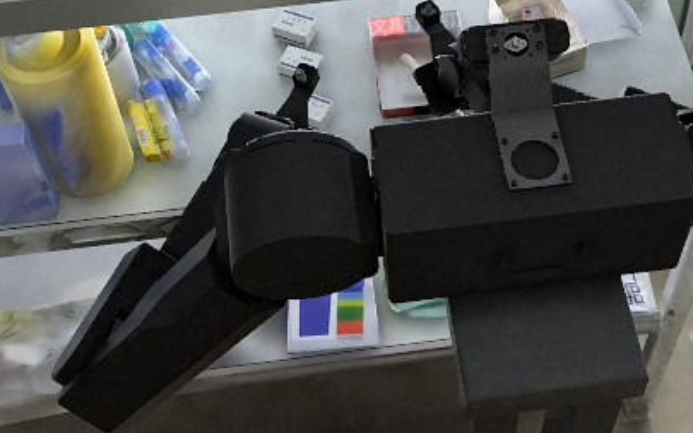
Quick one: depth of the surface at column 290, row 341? ~1.97 m
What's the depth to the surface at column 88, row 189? ~1.56 m
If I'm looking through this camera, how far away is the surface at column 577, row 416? ~1.08 m
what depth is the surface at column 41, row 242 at ~1.58 m
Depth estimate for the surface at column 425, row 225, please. ~0.95 m
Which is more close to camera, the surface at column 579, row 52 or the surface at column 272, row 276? The surface at column 272, row 276
